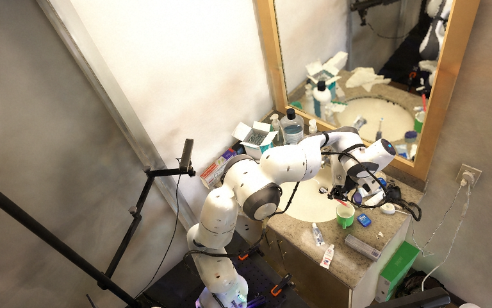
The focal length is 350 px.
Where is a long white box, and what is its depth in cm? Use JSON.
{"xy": [367, 253], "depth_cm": 140.9}
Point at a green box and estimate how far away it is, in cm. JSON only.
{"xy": [394, 277], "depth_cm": 178.0}
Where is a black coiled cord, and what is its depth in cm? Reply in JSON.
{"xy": [404, 206], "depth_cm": 152.6}
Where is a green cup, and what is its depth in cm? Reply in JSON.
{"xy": [346, 219], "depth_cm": 147.7}
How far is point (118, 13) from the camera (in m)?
1.16
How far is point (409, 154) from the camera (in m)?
1.49
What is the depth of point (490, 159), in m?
1.23
